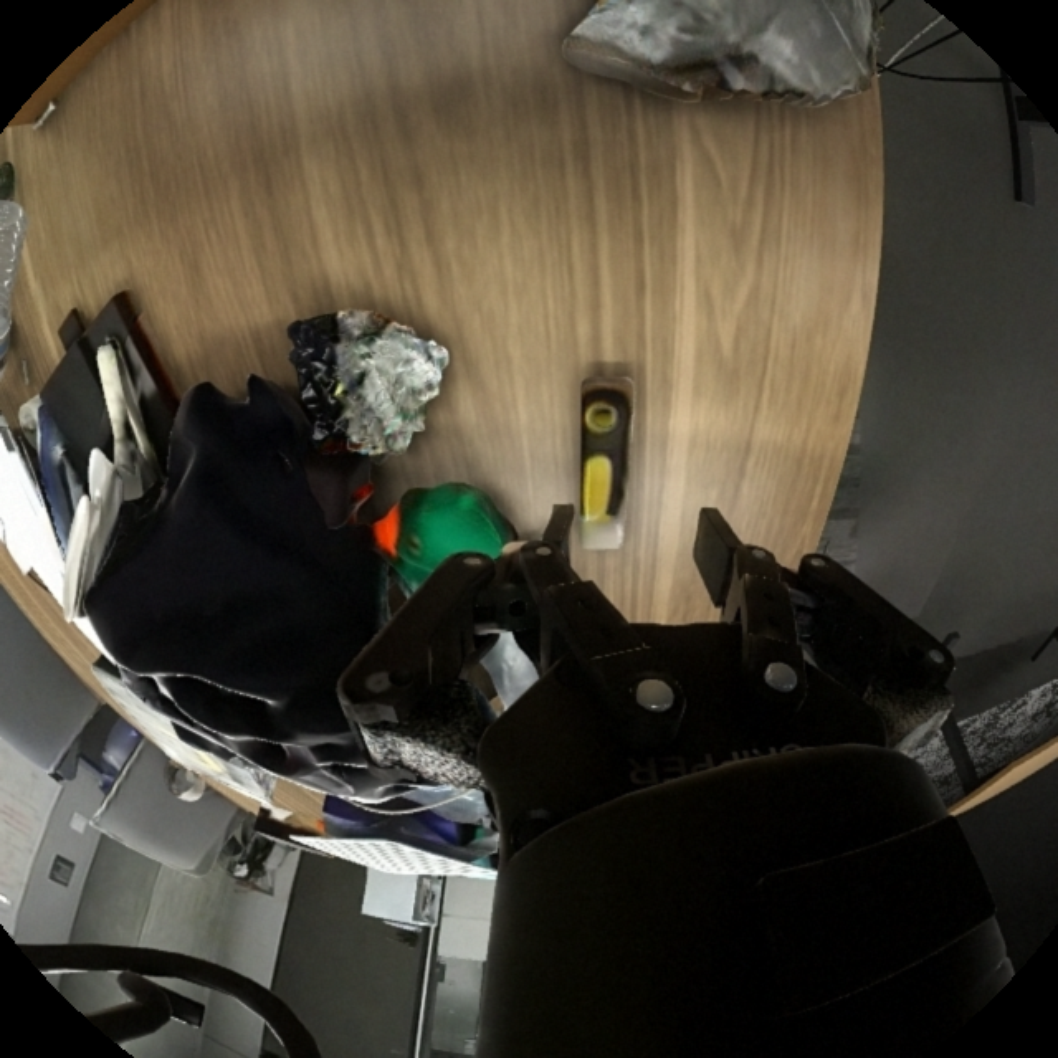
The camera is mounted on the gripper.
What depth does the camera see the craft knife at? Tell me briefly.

21.3 centimetres, roughly.

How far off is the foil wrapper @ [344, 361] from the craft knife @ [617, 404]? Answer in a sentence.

I'd say 13.1 centimetres.

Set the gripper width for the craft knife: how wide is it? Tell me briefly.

The craft knife: about 2.6 centimetres.

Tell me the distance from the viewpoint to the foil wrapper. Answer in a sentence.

I'd say 18.7 centimetres.

